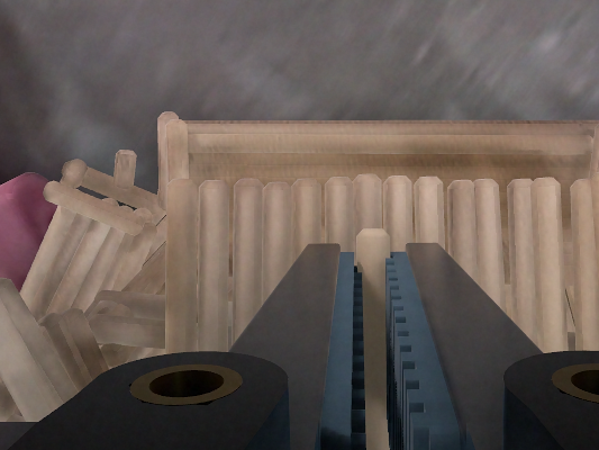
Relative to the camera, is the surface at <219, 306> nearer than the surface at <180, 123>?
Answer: Yes
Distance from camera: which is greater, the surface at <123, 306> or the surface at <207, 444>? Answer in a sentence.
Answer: The surface at <123, 306> lies farther out.
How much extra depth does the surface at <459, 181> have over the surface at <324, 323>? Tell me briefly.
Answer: 45 millimeters, approximately.
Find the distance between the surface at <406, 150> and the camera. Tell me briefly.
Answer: About 170 millimeters.
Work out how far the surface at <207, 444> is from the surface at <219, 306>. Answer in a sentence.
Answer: The distance is about 82 millimeters.
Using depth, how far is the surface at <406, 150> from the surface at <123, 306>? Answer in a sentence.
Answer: It comes to 72 millimeters.
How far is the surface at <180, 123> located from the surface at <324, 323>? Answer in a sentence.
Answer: They're about 107 millimeters apart.
